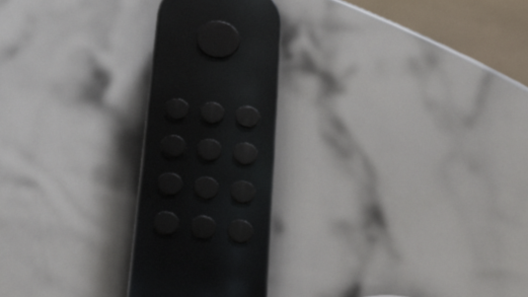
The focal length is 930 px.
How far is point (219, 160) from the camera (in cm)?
25.1
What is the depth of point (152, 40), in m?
0.279
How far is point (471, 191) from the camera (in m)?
0.269
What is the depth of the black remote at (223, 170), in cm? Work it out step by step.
Physical size ≈ 3.6 cm
Opposite edges: (141, 166), (274, 174)
Size in pixels = √((274 - 141)² + (174 - 166)²) = 133 px
Distance from the camera = focal length · physical size / size in pixels = 930 · 3.6 / 133 = 25.2 cm
